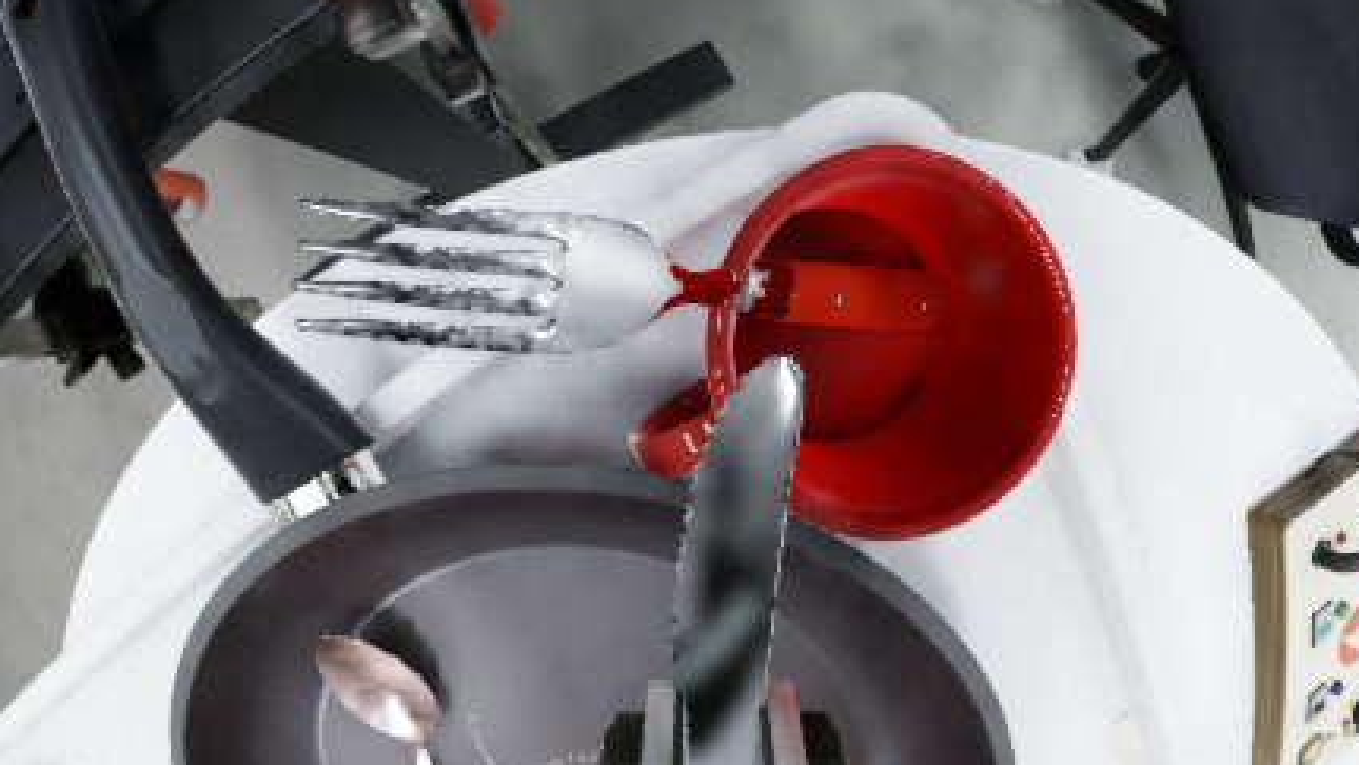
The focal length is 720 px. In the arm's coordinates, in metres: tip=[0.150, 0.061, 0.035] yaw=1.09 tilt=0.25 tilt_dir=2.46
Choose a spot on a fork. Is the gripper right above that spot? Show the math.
Fork: pixel (592, 286)
Spot straight below the gripper: (692, 525)
Offset right in the picture ≈ -0.021 m
Offset up in the picture ≈ 0.076 m
Picture right, in the arm's axes = (cos(yaw), sin(yaw)) = (cos(1.09), sin(1.09)) = (0.462, 0.887)
Picture up, in the arm's axes = (-sin(yaw), cos(yaw)) = (-0.887, 0.462)
Move = offset right × picture right + offset up × picture up = -0.021 × (0.462, 0.887) + 0.076 × (-0.887, 0.462) = (-0.077, 0.016) m
Goal = tip + move = (0.150, 0.061) + (-0.077, 0.016) = (0.073, 0.077) m
Length of the move = √((-0.077)² + 0.016²) = 0.079 m
Lined up (within 0.02 m)? 0.079 ≥ 0.02, so no
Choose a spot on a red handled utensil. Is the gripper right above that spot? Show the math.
Red handled utensil: pixel (342, 659)
Spot straight below the gripper: (692, 525)
Offset right in the picture ≈ -0.124 m
Offset up in the picture ≈ -0.049 m
Picture right, in the arm's axes = (cos(yaw), sin(yaw)) = (cos(1.09), sin(1.09)) = (0.462, 0.887)
Picture up, in the arm's axes = (-sin(yaw), cos(yaw)) = (-0.887, 0.462)
Move = offset right × picture right + offset up × picture up = -0.124 × (0.462, 0.887) + (-0.049) × (-0.887, 0.462) = (-0.014, -0.133) m
Goal = tip + move = (0.150, 0.061) + (-0.014, -0.133) = (0.136, -0.072) m
Length of the move = √((-0.014)² + (-0.133)²) = 0.134 m
Lined up (within 0.02 m)? 0.134 ≥ 0.02, so no
